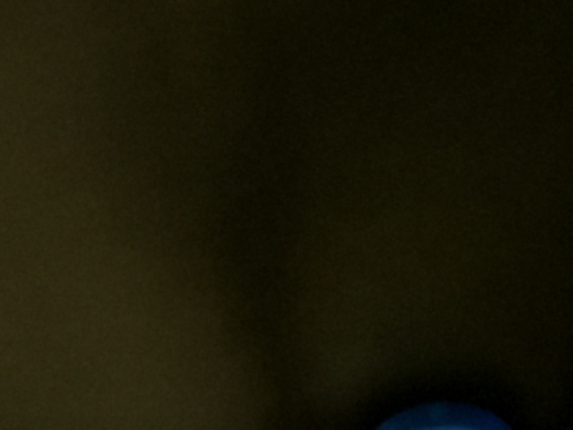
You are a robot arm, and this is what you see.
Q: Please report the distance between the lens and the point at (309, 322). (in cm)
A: 16.1 centimetres.
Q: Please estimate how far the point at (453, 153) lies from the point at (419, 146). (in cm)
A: 0.6 centimetres.
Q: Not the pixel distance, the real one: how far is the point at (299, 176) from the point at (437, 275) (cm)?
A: 3.3 centimetres.
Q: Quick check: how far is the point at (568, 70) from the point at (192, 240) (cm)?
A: 7.3 centimetres.
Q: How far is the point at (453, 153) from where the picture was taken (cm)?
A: 15.1 centimetres.
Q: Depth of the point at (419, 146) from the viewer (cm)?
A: 15.0 centimetres.
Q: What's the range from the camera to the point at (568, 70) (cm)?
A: 14.6 centimetres.
